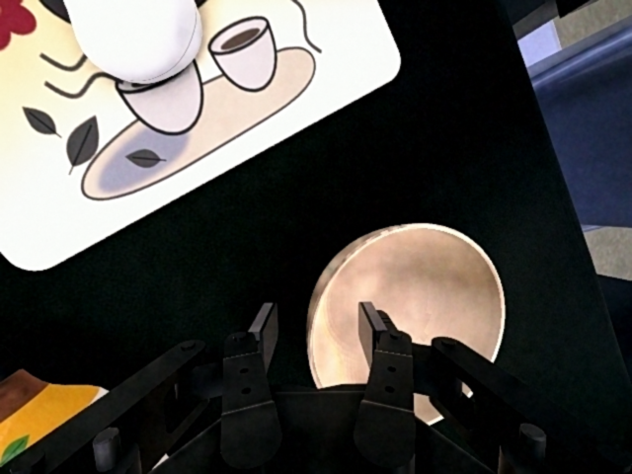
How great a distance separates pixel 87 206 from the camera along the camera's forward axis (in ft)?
0.489

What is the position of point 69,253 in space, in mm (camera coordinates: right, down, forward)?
(-139, 9, 150)

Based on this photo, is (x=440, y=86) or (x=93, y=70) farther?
(x=440, y=86)

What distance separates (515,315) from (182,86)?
12.07 inches

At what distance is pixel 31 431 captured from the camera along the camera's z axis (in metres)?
0.116

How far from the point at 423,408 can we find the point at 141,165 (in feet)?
0.718

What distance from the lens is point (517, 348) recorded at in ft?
0.780

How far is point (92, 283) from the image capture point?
0.157 metres

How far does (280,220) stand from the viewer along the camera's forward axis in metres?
0.177

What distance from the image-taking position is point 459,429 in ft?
0.293

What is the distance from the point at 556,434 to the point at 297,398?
0.063 m

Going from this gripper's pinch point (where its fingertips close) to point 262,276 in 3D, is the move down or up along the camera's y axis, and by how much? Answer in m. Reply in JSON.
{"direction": "up", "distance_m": 0.021}

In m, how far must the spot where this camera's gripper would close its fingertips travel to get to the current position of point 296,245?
0.055

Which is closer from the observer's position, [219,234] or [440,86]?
[219,234]

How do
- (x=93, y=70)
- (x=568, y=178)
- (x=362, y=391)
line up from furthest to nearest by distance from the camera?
(x=568, y=178) > (x=93, y=70) > (x=362, y=391)

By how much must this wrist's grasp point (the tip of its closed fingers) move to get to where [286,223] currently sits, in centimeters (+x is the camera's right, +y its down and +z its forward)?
(-2.1, -5.6, 2.9)

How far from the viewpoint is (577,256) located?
24.1 centimetres

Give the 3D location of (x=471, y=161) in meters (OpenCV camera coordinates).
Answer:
(0.120, -0.058, 0.205)

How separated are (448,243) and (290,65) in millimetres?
145

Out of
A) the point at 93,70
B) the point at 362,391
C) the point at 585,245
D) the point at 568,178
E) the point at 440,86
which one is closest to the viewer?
the point at 362,391

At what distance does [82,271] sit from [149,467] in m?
0.126

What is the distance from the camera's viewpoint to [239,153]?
6.43 inches

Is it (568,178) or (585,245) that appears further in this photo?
(568,178)

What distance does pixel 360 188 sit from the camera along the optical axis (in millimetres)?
187

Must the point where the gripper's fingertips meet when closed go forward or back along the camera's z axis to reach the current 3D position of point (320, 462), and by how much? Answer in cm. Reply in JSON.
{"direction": "back", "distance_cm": 9.2}

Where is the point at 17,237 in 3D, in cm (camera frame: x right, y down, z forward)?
(-16.1, 0.0, 14.3)

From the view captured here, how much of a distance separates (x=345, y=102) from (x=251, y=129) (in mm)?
64
